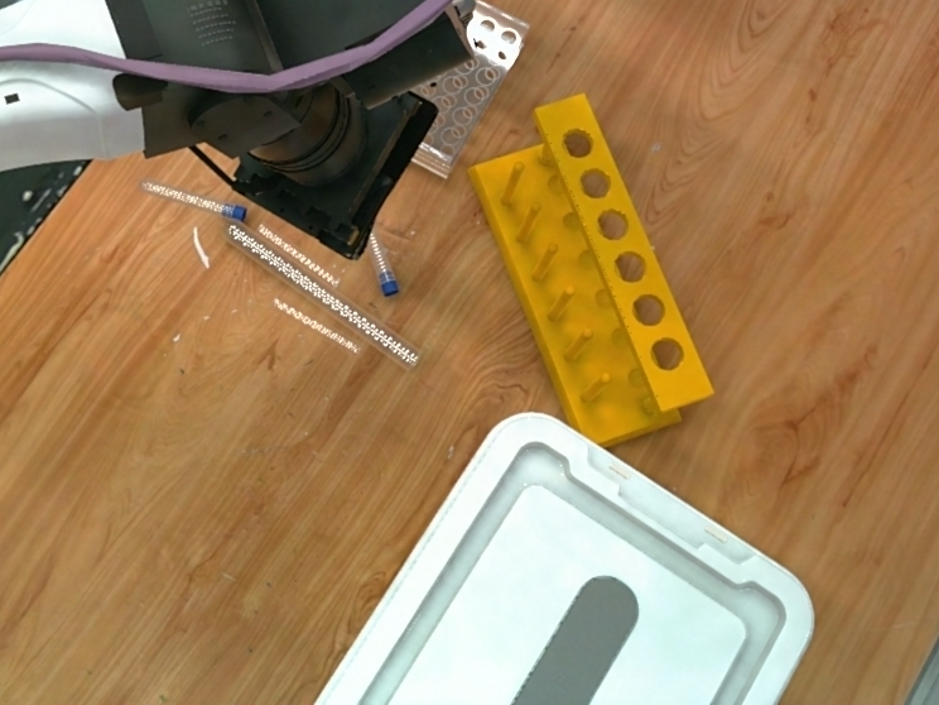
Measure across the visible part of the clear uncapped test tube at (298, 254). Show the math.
Real size ≈ 7.8 cm
Opposite edges: (258, 226), (341, 285)
Size in the image = √((341 − 258)² + (285 − 226)²) = 102 px
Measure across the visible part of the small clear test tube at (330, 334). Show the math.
Real size ≈ 7.8 cm
Opposite edges: (273, 300), (363, 353)
Size in the image = √((363 − 273)² + (353 − 300)²) = 104 px
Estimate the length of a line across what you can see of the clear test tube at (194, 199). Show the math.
Real size ≈ 7.5 cm
Opposite edges: (139, 183), (232, 211)
Size in the image = √((232 − 139)² + (211 − 183)²) = 97 px
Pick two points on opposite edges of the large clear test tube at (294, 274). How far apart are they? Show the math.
Real size ≈ 17.9 cm
Opposite edges: (222, 223), (417, 362)
Size in the image = √((417 − 222)² + (362 − 223)²) = 239 px
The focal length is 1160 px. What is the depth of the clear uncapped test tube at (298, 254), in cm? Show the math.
Distance = focal length × real size / size in the image = 1160 × 7.8 / 102 = 88.7 cm
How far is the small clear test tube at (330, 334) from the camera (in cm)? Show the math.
Distance = focal length × real size / size in the image = 1160 × 7.8 / 104 = 87.0 cm
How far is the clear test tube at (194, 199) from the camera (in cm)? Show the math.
Distance = focal length × real size / size in the image = 1160 × 7.5 / 97 = 89.7 cm
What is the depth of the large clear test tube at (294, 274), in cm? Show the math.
Distance = focal length × real size / size in the image = 1160 × 17.9 / 239 = 86.9 cm
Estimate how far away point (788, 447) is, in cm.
85.0
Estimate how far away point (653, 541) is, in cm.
68.3
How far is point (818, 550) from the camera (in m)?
0.830
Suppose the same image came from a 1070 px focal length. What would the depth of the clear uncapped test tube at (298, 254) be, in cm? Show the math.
Distance = focal length × real size / size in the image = 1070 × 7.8 / 102 = 81.8 cm
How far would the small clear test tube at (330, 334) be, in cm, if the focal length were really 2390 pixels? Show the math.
Distance = focal length × real size / size in the image = 2390 × 7.8 / 104 = 179.2 cm
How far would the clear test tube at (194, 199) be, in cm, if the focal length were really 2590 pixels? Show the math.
Distance = focal length × real size / size in the image = 2590 × 7.5 / 97 = 200.3 cm
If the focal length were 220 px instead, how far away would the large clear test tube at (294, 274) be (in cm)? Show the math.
Distance = focal length × real size / size in the image = 220 × 17.9 / 239 = 16.5 cm
